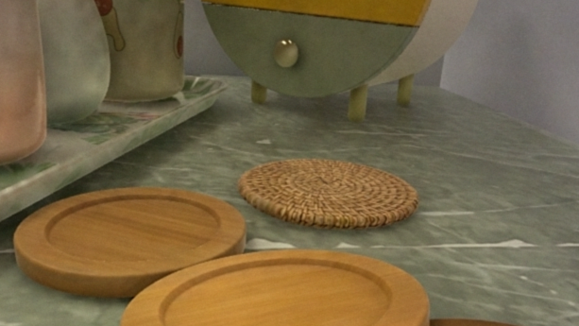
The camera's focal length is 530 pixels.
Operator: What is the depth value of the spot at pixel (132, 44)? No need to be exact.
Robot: That's 44 cm.
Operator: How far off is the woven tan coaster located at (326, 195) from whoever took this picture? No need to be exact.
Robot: It's 28 cm away.
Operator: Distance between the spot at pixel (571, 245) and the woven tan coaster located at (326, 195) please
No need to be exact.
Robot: My estimate is 12 cm.
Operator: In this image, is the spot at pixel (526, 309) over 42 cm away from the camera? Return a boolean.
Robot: False
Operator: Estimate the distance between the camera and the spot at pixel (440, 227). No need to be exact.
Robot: Somewhere near 26 cm.
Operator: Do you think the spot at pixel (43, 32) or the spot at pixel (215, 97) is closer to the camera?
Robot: The spot at pixel (43, 32) is the nearer one.
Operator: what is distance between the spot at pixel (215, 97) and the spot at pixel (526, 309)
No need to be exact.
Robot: Somewhere around 36 cm.
